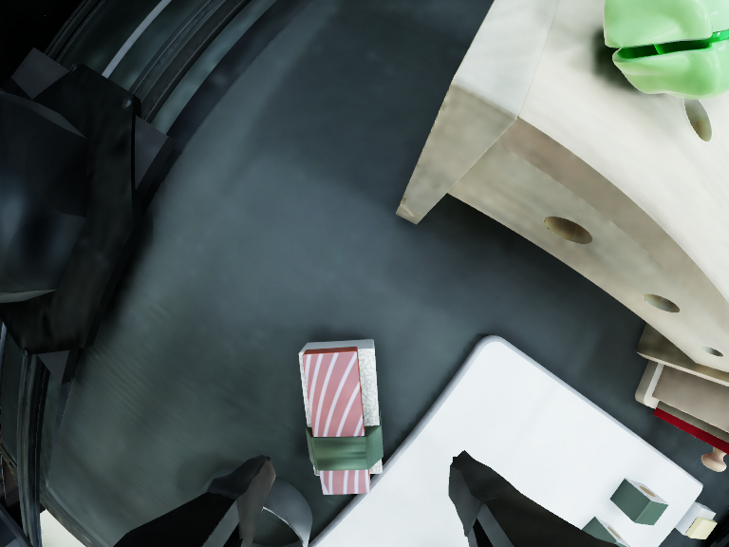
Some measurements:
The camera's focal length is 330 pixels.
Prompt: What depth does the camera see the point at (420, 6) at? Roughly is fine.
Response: Approximately 17 centimetres.

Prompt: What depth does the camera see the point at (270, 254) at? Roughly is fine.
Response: Approximately 17 centimetres.

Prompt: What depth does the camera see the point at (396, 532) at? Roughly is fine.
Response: Approximately 17 centimetres.

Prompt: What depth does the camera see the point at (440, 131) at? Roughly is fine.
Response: Approximately 6 centimetres.

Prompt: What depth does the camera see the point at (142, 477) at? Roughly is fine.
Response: Approximately 18 centimetres.

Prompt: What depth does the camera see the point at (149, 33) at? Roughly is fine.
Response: Approximately 17 centimetres.

